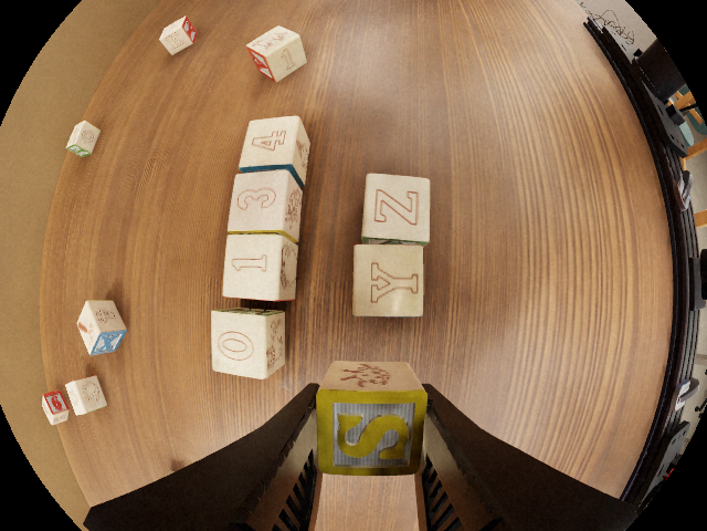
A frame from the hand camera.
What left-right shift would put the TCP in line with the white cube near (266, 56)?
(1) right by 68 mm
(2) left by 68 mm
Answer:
(2)
